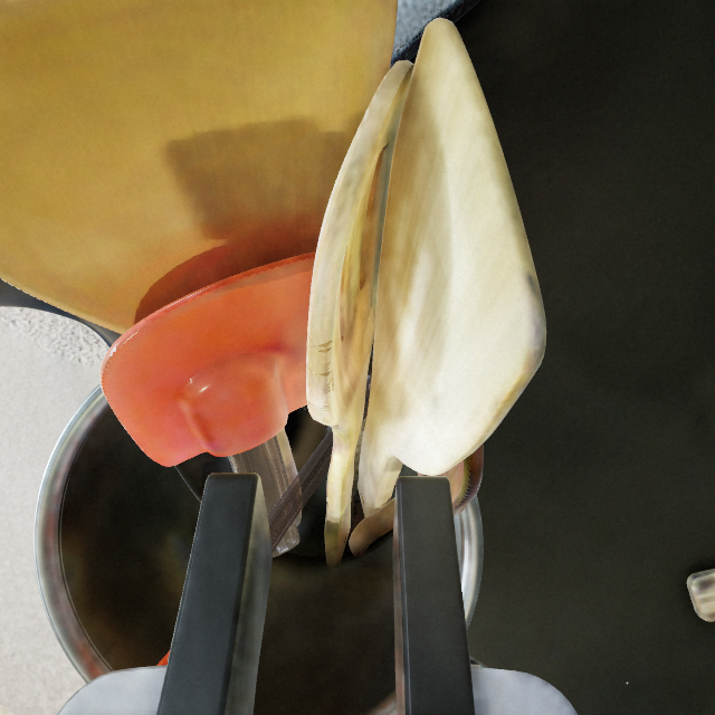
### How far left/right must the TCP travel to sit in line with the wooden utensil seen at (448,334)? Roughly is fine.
Seen from the wrist camera, the wooden utensil seen at (448,334) is offset from the fingertips by 2 centimetres right.

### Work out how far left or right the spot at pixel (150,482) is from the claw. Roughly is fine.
The horizontal offset in the image from the tool tip to the spot at pixel (150,482) is 9 centimetres left.

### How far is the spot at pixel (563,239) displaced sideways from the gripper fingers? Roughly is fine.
The left-right offset of the spot at pixel (563,239) with respect to the end effector is 11 centimetres right.

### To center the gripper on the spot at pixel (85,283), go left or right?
To line up with the spot at pixel (85,283), the gripper must shift left.

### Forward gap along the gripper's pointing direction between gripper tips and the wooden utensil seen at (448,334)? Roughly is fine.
Along the tool axis, the wooden utensil seen at (448,334) sits beyond the tool tip by 3 centimetres.

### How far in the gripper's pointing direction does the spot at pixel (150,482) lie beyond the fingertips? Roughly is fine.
The fingertips would draw even with the spot at pixel (150,482) after a forward move of 13 centimetres.

